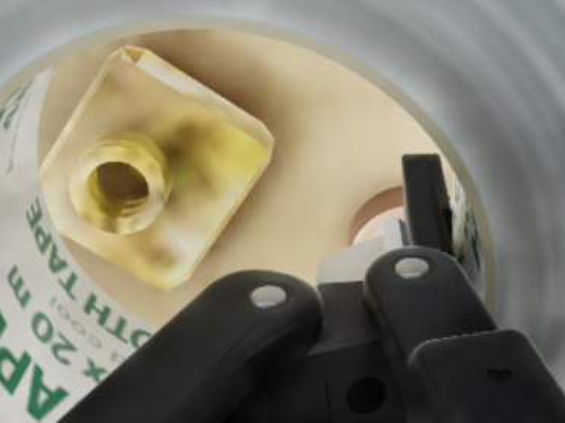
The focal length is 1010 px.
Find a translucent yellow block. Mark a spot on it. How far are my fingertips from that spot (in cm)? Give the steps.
Where the fingertips would meet: at (544, 207), depth ≈ 16.9 cm
Translucent yellow block: at (170, 158), depth ≈ 26.4 cm
Ahead = object depth - fingertip depth = 26.4 - 16.9 = 9.5 cm
Right of the fingertips ≈ -8.1 cm
Down from the fingertips ≈ -0.7 cm
Total distance = √(ahead² + right² + down²) = √(9.5² + (-8.1)² + (-0.7)²) = 12.5 cm
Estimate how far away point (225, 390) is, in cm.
10.3
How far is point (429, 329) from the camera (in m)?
0.110
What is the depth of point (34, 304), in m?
0.167
